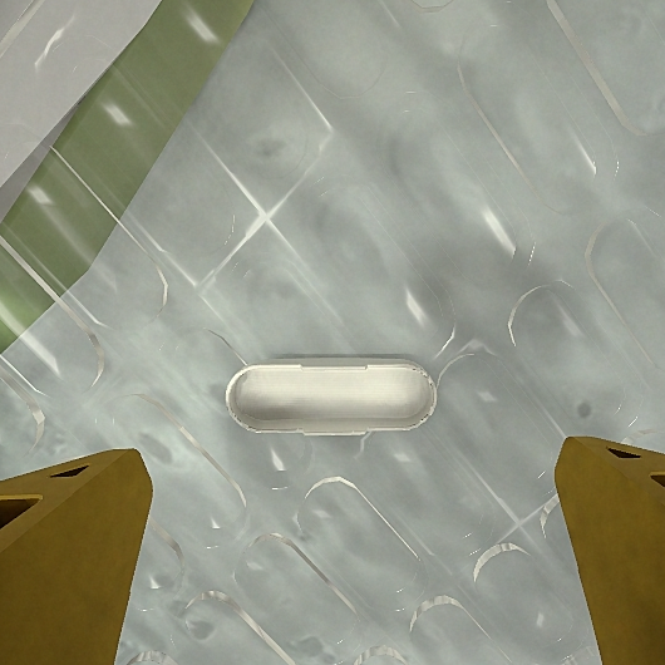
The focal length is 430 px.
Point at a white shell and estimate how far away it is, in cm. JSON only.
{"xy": [323, 392], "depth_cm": 14.8}
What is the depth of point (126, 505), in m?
0.085
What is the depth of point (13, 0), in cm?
14.0
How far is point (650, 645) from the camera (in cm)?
6.8
